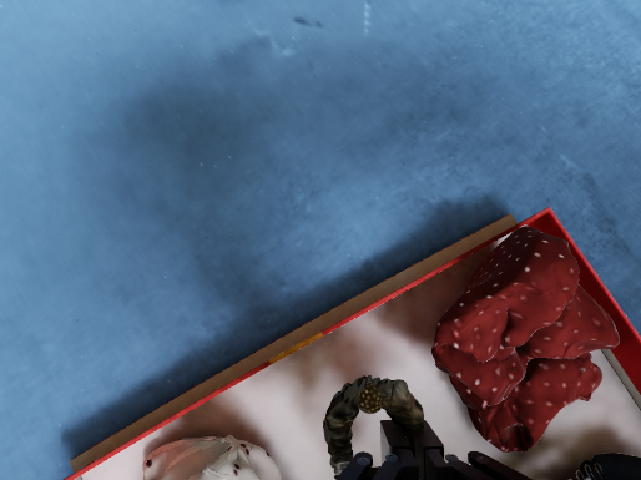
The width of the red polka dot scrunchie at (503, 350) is 7.6 cm.
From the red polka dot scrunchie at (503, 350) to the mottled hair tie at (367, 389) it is 6.2 cm.
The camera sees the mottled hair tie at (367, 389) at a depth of 16.6 cm.
